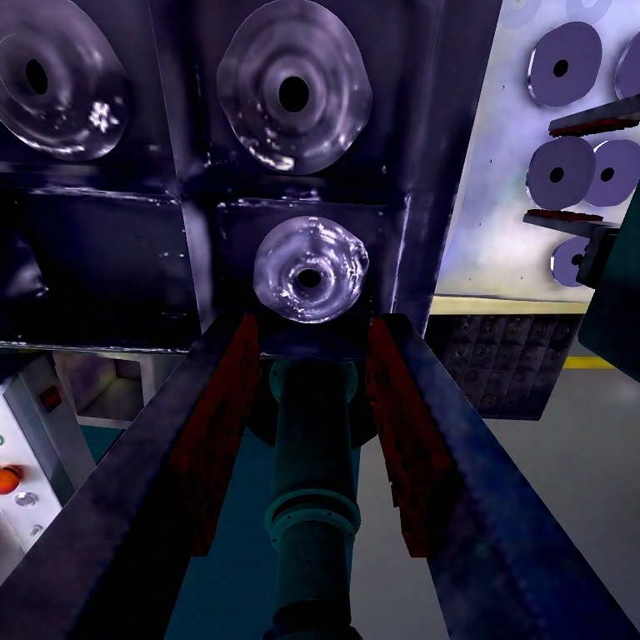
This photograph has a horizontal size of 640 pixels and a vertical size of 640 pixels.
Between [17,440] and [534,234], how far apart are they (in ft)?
1.75

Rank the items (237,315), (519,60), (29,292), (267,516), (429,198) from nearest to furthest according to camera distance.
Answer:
(237,315) < (429,198) < (29,292) < (519,60) < (267,516)

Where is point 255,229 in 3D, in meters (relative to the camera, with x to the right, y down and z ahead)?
(-0.023, -0.032, 0.110)

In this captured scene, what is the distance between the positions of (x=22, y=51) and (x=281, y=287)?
9.0 centimetres

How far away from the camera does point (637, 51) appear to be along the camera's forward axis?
186 millimetres

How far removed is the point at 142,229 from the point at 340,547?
1.666ft

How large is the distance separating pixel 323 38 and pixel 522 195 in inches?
7.95

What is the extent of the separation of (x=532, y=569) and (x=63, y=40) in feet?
0.44

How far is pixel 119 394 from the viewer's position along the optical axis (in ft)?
2.68

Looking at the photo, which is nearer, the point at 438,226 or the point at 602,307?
the point at 438,226

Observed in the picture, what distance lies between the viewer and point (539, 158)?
0.614ft

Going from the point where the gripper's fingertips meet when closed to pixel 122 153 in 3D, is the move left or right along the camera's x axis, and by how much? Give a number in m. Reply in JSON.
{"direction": "left", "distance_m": 0.061}

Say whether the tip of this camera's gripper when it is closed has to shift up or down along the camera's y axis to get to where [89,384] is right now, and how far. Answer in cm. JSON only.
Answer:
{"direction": "down", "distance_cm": 15.0}

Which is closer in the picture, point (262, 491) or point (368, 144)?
point (368, 144)

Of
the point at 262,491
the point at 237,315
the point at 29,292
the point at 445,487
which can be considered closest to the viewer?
the point at 445,487

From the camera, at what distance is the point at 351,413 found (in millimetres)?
943

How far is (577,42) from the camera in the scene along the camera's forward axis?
0.603 feet

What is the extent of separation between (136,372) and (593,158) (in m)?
0.98

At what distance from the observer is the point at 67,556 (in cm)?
2.4

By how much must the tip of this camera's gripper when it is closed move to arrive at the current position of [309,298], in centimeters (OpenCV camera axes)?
(-0.2, -1.4, 4.0)

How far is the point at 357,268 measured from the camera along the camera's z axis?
4.37 inches

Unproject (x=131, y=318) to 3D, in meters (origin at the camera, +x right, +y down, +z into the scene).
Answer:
(-0.076, -0.001, 0.127)

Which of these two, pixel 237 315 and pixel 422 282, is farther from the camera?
pixel 422 282

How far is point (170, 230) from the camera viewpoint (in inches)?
4.35

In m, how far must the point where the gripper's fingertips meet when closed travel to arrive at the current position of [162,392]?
0.04

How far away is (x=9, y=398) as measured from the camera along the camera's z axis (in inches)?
12.86

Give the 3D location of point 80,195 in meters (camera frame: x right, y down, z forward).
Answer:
(-0.080, -0.042, 0.105)
